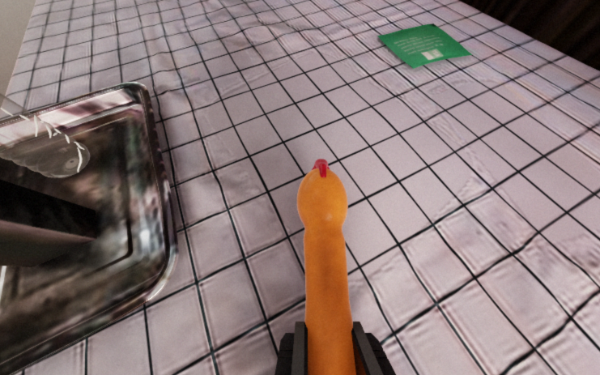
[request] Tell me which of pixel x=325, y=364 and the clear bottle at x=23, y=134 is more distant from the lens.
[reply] The clear bottle at x=23, y=134.
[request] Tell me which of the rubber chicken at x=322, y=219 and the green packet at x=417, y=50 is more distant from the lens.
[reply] The green packet.
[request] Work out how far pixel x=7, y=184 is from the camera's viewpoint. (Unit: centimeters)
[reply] 12.8 centimeters.
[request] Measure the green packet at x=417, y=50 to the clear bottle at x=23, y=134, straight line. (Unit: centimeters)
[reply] 42.7 centimeters.
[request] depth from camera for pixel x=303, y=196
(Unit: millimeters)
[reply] 124 millimeters.
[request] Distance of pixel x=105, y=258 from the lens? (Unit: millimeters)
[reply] 163 millimeters.
